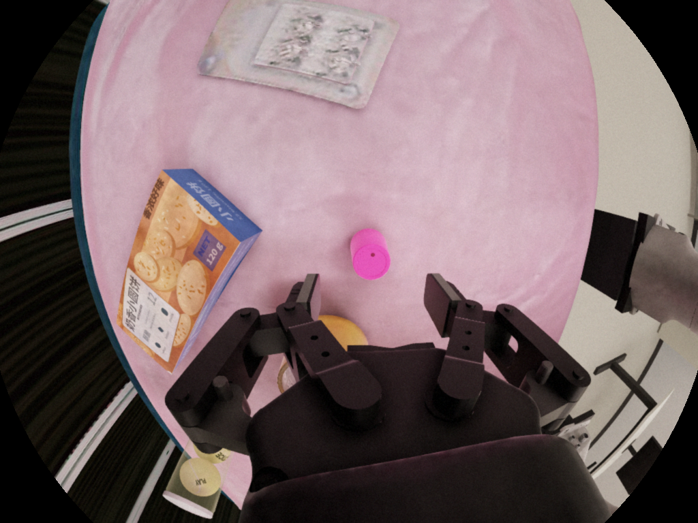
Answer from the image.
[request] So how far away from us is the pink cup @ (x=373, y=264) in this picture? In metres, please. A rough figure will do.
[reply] roughly 0.18 metres
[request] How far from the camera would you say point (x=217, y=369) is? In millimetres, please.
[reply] roughly 66 millimetres
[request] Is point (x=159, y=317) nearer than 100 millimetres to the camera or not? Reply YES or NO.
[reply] NO
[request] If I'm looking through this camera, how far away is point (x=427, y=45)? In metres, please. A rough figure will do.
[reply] roughly 0.16 metres
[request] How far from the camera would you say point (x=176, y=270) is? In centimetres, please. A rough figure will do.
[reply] roughly 18 centimetres
